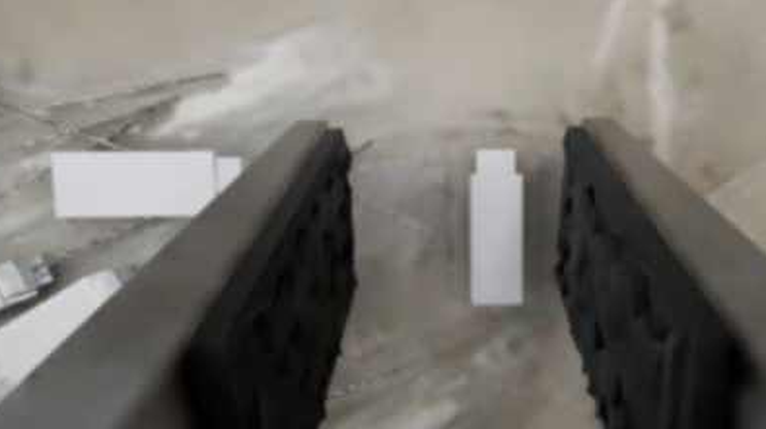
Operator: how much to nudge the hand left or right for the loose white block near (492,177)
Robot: 5 millimetres to the right
